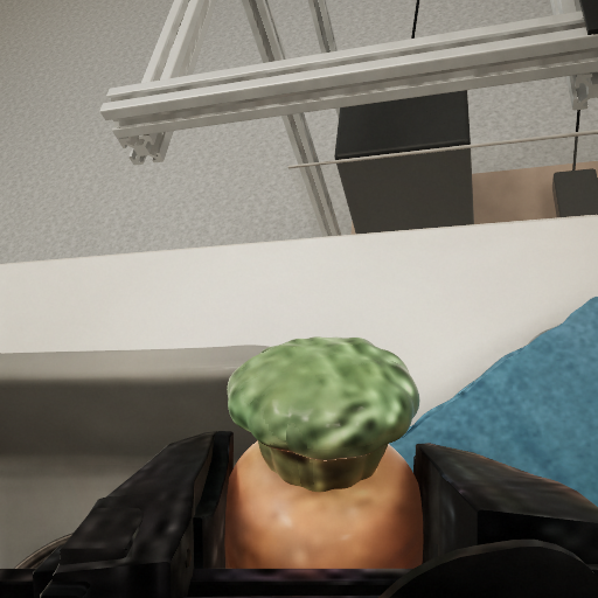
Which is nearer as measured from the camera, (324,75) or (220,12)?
(324,75)

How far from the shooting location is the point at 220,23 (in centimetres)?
169.1

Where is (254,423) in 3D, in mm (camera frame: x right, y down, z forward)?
(-7, 19, 94)

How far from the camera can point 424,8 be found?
58.50 inches

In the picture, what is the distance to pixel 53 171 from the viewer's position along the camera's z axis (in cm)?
149.5

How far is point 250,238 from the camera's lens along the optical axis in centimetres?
119.7

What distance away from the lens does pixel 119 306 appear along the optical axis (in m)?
0.24

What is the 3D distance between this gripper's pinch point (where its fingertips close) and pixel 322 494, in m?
0.03

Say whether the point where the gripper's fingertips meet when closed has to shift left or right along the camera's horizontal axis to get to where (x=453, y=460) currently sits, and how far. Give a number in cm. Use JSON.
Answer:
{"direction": "right", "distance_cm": 2.1}

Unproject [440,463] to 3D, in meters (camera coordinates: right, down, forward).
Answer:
(0.023, 0.026, 0.099)

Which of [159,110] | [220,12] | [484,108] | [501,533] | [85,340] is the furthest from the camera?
[220,12]

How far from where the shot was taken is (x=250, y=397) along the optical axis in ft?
0.32

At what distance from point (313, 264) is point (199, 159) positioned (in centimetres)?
121.0

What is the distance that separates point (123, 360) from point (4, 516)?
0.382 ft

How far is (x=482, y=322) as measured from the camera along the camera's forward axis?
0.20 metres

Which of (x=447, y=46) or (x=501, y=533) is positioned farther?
(x=447, y=46)

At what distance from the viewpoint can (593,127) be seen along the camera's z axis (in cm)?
113.5

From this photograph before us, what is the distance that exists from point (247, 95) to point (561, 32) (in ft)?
0.49

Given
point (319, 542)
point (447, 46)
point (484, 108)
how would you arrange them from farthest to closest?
point (484, 108)
point (447, 46)
point (319, 542)

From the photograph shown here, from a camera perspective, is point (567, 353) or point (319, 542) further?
point (567, 353)

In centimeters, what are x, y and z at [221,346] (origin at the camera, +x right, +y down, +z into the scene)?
(-2.7, 1.6, 21.6)

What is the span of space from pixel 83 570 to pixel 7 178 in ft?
5.40

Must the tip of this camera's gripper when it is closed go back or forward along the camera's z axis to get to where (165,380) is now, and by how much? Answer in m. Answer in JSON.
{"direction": "forward", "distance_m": 0.085}

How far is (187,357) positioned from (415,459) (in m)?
0.11

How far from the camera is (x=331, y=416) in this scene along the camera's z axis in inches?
3.55

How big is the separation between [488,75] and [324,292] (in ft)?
0.49

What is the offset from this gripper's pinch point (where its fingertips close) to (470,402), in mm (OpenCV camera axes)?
(42, -10, 45)
